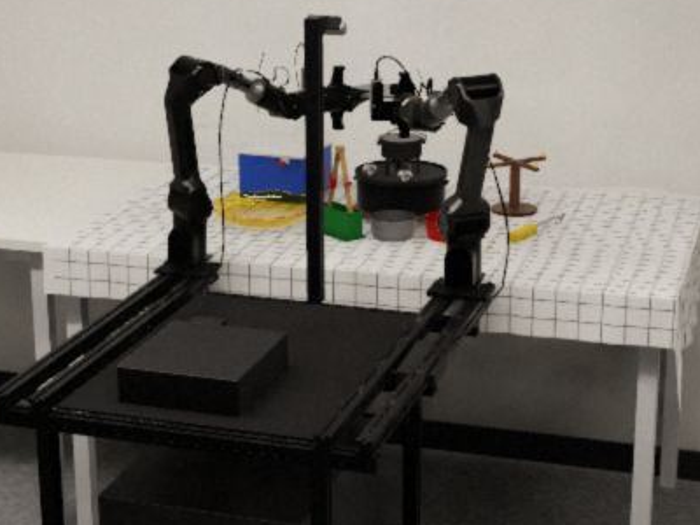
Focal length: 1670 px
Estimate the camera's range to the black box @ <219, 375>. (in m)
2.88
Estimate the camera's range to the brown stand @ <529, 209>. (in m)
4.01
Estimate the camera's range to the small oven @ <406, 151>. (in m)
3.91
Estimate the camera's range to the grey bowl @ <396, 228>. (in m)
3.76
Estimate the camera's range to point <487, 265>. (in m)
3.60
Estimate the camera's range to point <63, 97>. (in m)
4.56
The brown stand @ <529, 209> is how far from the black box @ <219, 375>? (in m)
1.34
